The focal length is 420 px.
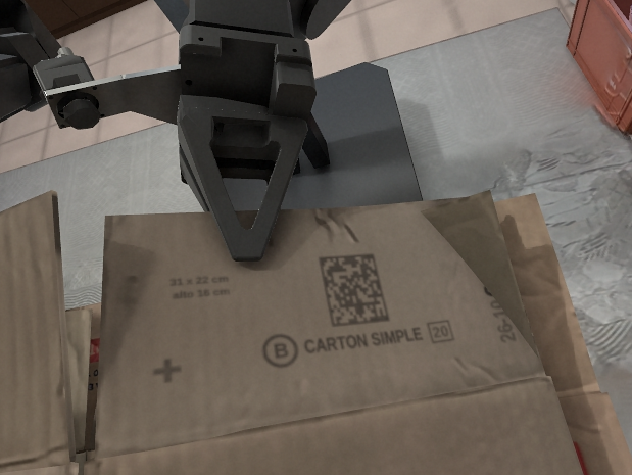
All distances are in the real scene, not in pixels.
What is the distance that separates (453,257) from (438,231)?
1.7 cm

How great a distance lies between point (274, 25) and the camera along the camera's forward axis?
234mm

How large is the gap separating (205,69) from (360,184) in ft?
3.306

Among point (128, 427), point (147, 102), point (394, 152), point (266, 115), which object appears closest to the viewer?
point (128, 427)

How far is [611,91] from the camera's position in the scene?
126.6cm

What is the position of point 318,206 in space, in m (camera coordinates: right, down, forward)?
(0.006, -0.089, 1.224)

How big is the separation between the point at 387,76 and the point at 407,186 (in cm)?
39.8

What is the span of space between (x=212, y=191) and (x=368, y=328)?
102 millimetres

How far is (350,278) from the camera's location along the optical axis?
21.9 cm

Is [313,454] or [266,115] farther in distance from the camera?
[266,115]

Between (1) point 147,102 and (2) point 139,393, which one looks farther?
(1) point 147,102

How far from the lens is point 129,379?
17.1cm

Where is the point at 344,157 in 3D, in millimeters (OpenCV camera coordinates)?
(85, -237, 1257)

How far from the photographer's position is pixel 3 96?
442mm

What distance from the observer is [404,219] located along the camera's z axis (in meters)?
0.241

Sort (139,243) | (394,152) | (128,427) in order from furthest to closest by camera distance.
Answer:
(394,152), (139,243), (128,427)

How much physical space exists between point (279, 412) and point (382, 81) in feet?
4.226

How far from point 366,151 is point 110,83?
3.493ft

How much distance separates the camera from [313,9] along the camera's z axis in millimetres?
293

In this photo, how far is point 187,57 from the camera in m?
0.210

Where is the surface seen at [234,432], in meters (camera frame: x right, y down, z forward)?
(-0.033, 0.079, 0.172)

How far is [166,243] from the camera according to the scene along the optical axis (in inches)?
8.00

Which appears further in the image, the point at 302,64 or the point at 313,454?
the point at 302,64
